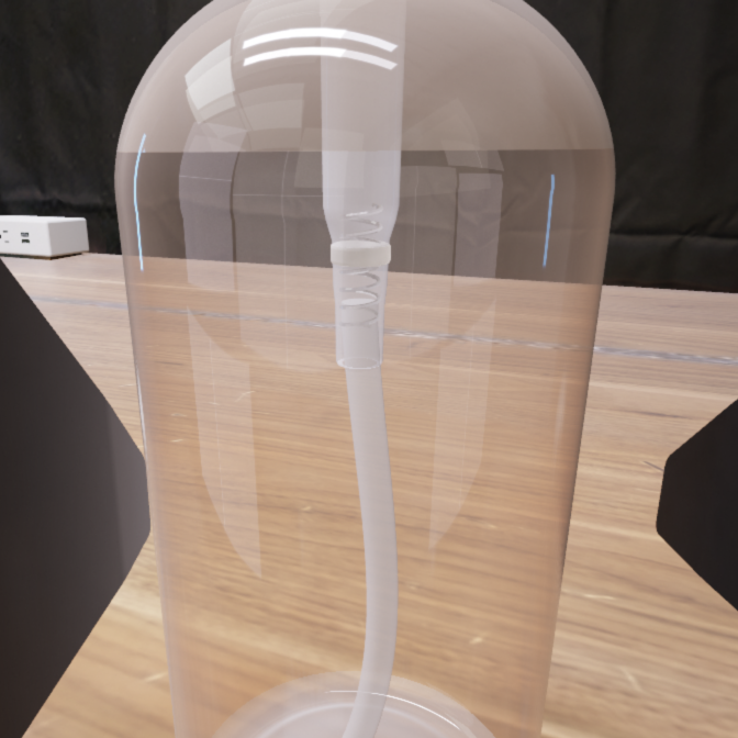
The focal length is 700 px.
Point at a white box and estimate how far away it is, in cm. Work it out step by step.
Pixel: (65, 231)
Opposite edges: (28, 259), (30, 216)
Span in pixels = √((30 - 28)² + (259 - 216)²) = 43 px
Physical span ≈ 5.6 cm
Depth = focal length · physical span / span in pixels = 700 · 5.6 / 43 = 91.2 cm
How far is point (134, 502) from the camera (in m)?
0.093
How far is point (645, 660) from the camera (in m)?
0.189
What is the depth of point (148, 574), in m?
0.229
